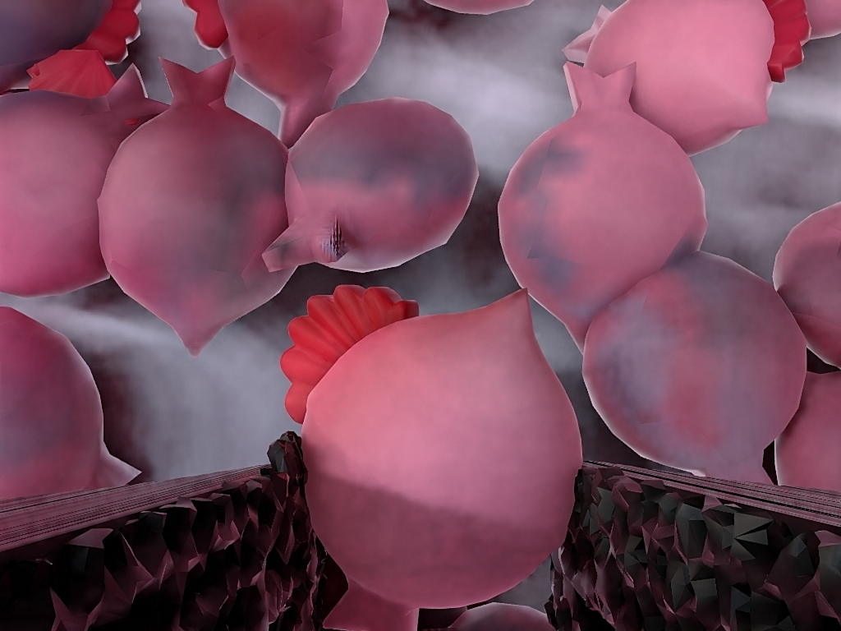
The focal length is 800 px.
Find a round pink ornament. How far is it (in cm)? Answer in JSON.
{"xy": [400, 490], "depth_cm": 7.7}
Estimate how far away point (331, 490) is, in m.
0.081
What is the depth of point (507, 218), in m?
0.120
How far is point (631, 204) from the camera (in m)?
0.112
